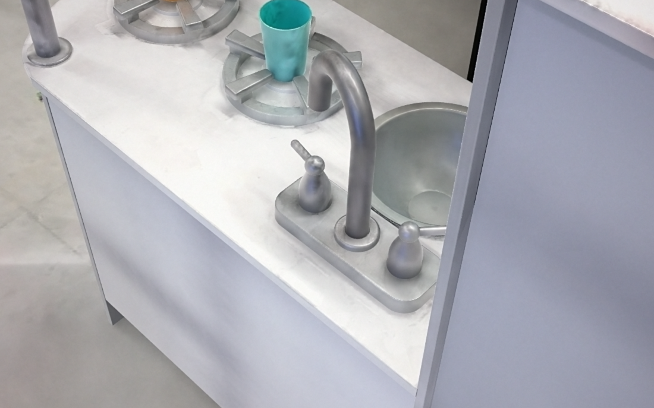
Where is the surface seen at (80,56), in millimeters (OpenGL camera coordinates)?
(-248, 149, -904)

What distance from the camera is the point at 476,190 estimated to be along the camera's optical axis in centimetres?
50.4

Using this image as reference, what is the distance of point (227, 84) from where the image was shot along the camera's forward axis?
0.843m

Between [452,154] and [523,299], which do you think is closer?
[523,299]

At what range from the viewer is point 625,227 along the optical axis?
439 millimetres

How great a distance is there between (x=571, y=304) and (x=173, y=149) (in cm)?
43.7

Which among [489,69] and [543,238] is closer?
[489,69]

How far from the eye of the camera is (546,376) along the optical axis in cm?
55.9

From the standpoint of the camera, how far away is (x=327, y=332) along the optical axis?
2.435 ft

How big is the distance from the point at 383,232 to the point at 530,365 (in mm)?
211

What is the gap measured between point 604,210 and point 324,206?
0.341 metres

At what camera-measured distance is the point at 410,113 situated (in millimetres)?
858

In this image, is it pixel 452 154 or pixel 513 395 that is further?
pixel 452 154

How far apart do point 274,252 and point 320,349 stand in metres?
0.096

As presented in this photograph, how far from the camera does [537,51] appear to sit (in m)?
0.416

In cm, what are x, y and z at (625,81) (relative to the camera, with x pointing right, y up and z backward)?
(13.0, 5.3, -39.0)

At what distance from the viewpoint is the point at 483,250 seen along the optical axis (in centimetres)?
53.2
